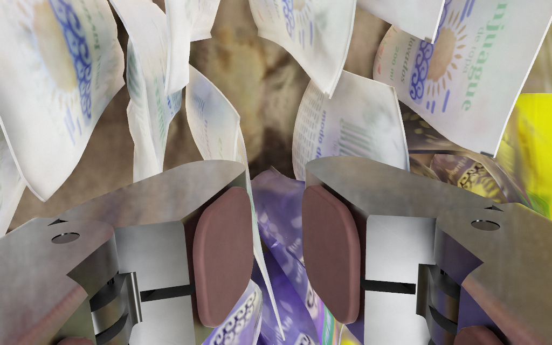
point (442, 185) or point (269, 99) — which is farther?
point (269, 99)

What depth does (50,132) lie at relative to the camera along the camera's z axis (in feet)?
0.603

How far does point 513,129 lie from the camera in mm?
264

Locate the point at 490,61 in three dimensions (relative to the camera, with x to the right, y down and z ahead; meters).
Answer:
(0.100, -0.052, 0.227)

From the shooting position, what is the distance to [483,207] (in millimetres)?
102

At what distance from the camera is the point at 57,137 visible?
189mm

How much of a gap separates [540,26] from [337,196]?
14.0cm

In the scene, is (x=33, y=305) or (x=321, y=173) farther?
(x=321, y=173)

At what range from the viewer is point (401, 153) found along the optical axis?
217mm

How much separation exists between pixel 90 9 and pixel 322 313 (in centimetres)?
20.0

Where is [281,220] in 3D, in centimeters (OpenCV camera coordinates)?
(0.3, 3.1, 31.7)

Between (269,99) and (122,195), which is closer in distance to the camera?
(122,195)

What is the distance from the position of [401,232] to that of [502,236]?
0.067ft

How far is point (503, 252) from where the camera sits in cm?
8.0

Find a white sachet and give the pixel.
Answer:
[191, 23]

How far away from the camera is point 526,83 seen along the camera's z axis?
322 mm

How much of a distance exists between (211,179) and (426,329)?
0.063 meters

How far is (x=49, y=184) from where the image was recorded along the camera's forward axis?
0.172 m
